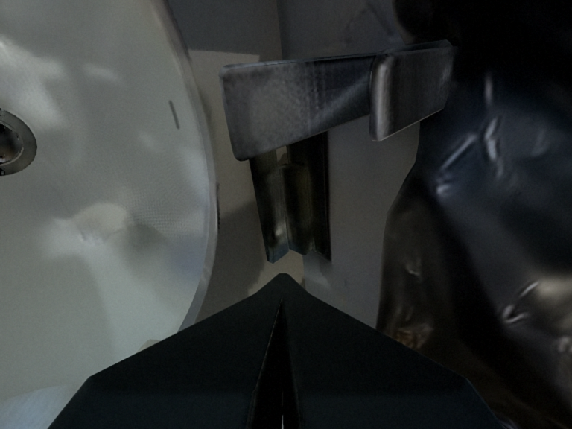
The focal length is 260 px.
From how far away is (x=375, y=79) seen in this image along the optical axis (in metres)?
0.09

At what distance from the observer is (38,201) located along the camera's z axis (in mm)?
258

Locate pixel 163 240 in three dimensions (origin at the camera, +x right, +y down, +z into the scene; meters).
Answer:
(-0.132, 0.028, 0.283)

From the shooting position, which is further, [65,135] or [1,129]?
[65,135]

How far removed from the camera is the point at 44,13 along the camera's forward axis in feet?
0.67

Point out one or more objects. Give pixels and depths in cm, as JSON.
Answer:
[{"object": "dark elongated slab", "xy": [267, 169], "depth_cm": 25.5}, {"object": "chrome tap lever", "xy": [416, 96], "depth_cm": 11.0}]

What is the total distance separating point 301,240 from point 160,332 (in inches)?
6.77

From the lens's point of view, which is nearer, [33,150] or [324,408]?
[324,408]

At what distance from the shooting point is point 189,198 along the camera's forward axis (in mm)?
262

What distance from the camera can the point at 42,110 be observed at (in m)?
0.24

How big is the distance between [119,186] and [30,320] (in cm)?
14.7

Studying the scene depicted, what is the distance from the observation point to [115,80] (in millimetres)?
235

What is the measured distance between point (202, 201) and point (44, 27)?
0.604 ft

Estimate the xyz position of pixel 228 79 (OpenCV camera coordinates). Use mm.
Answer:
(-18, -43, 83)

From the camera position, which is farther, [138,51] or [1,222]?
[1,222]

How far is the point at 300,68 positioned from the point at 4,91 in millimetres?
277

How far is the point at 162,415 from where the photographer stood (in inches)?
0.93

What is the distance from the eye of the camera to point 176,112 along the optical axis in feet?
0.75
